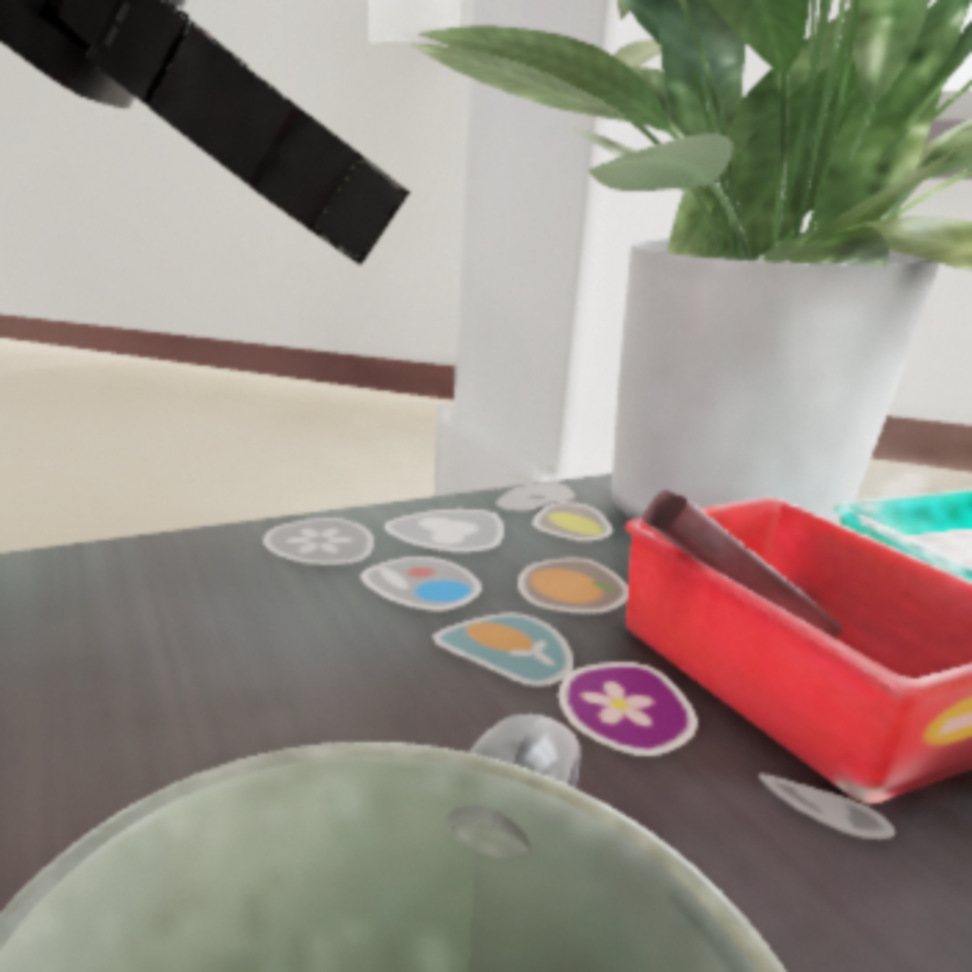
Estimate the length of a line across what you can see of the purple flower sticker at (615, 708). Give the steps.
Physical span ≈ 5.3 cm
Endpoints: (562, 708), (691, 708)
Span in pixels = 691 - 562 = 129 px
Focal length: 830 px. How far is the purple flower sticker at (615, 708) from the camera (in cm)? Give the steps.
Depth = focal length · physical span / span in pixels = 830 · 5.3 / 129 = 34.1 cm
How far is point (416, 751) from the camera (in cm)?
12.8
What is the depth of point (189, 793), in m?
0.120
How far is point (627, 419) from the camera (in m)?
0.505
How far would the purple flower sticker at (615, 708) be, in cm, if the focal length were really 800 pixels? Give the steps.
Depth = focal length · physical span / span in pixels = 800 · 5.3 / 129 = 32.9 cm
